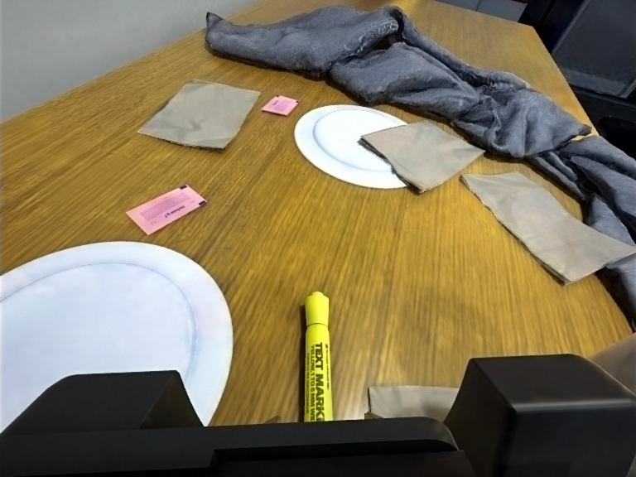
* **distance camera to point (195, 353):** 20.3 cm
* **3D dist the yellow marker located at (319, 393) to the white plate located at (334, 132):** 31.1 cm
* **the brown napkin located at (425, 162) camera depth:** 38.5 cm
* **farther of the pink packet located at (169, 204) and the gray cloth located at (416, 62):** the gray cloth
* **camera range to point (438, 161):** 39.6 cm
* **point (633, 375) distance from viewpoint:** 9.7 cm
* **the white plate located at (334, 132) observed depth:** 39.2 cm
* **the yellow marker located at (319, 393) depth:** 18.6 cm
